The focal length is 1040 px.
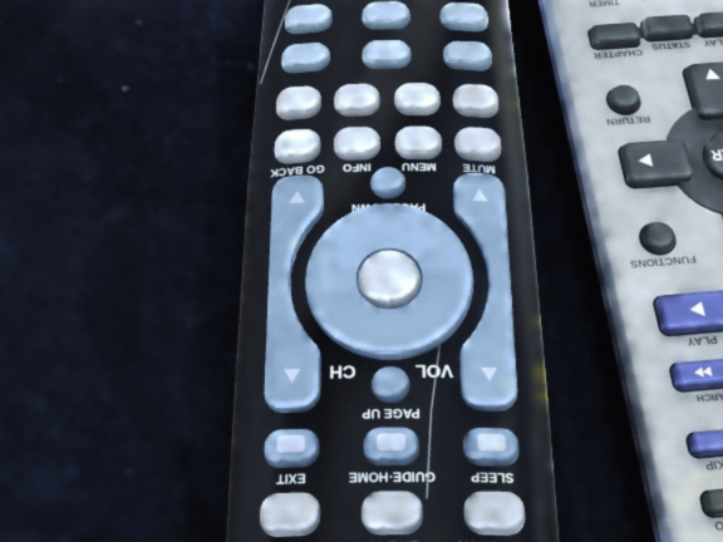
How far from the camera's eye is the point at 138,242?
0.629 ft

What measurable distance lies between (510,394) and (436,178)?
3.8 centimetres

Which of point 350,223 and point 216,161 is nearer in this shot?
point 350,223

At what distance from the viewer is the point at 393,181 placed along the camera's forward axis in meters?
0.167

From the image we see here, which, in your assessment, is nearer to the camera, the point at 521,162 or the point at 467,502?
the point at 467,502

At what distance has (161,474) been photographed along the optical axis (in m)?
0.174

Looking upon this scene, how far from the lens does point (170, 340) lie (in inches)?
7.19

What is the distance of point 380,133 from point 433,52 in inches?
0.74

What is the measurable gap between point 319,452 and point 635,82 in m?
0.088

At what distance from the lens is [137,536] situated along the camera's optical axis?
0.171 meters

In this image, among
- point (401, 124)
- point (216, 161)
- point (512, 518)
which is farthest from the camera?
point (216, 161)

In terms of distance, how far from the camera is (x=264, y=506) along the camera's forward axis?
0.486 ft

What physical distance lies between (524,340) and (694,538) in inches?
1.48

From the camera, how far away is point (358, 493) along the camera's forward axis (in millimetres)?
149

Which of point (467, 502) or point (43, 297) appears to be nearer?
point (467, 502)

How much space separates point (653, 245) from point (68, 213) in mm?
108

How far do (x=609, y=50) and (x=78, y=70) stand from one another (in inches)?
4.18

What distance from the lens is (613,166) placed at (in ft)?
0.579

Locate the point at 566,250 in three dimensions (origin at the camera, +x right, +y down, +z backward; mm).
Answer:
(37, -4, -186)

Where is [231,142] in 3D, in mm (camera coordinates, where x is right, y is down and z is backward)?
(-25, -24, -197)

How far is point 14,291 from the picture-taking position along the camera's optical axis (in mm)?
195

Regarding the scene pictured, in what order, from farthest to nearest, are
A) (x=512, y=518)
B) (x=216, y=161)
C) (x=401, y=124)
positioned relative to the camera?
(x=216, y=161), (x=401, y=124), (x=512, y=518)

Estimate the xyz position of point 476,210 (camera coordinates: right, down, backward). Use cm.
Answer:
(1.8, -1.0, -16.5)
